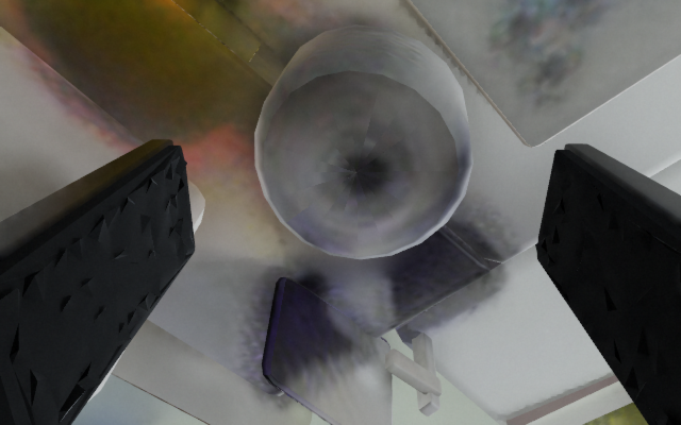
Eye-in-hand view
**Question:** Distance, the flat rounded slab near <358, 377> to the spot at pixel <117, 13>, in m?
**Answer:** 0.121 metres or so.

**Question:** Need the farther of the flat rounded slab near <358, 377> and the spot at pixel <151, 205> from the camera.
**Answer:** I think the flat rounded slab near <358, 377>.

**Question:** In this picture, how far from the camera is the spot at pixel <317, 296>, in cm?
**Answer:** It's roughly 15.2 centimetres from the lens.

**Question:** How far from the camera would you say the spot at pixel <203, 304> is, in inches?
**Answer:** 6.4 inches or so.

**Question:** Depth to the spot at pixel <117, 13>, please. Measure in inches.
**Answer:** About 4.4 inches.

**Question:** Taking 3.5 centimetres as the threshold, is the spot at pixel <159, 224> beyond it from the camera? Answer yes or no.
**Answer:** yes

